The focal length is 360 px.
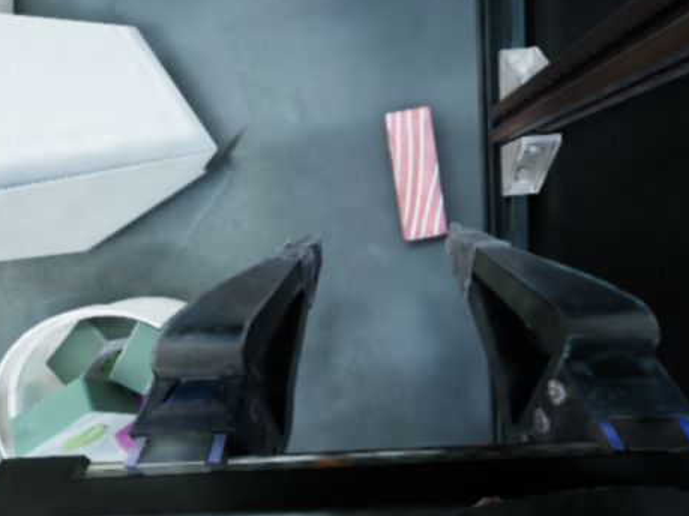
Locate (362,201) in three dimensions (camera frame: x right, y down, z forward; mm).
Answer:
(13, -36, 226)

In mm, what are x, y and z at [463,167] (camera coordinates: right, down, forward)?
(75, -57, 220)

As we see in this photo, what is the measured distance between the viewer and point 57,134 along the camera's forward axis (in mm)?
148

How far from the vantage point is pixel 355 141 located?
221 mm

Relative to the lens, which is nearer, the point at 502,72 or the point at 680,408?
the point at 680,408

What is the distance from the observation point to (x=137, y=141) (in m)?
0.170

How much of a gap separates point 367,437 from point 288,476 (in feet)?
0.678

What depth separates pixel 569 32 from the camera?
0.159 metres

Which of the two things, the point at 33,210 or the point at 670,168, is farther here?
the point at 33,210

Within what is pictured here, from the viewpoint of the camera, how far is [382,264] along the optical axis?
0.230m

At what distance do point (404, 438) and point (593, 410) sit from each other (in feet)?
0.681

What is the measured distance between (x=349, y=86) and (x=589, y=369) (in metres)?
0.200

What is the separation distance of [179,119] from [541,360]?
197 mm

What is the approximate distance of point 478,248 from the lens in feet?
0.374

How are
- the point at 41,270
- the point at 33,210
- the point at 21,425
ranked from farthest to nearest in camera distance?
the point at 41,270, the point at 21,425, the point at 33,210

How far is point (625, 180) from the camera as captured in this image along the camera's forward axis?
131 millimetres

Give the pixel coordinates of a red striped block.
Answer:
[418, 143]

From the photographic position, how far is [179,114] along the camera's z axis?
0.192 meters
